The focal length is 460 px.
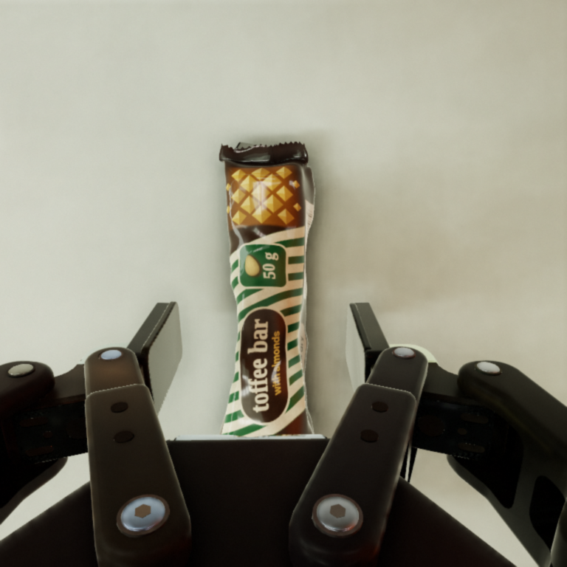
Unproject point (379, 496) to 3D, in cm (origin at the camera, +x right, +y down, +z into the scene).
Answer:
(1.3, 3.0, 6.5)

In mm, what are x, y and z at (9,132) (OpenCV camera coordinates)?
(-113, -62, 190)

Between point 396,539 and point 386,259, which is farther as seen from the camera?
point 386,259

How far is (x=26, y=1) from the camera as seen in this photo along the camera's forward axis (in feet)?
0.642

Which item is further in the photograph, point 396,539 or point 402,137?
point 402,137

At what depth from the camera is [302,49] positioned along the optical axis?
193mm

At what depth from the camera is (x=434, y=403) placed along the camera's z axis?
0.106 metres

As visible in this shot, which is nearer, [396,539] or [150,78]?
[396,539]

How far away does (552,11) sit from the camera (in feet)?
0.635

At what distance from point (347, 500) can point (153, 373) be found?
75mm

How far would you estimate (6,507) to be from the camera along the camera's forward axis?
98 millimetres

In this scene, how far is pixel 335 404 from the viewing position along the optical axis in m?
0.179

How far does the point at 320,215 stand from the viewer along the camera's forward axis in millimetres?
186

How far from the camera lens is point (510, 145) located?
18.8cm

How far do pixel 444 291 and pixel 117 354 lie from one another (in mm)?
127

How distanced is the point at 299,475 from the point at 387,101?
0.161 m

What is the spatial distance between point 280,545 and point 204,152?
15.7 centimetres
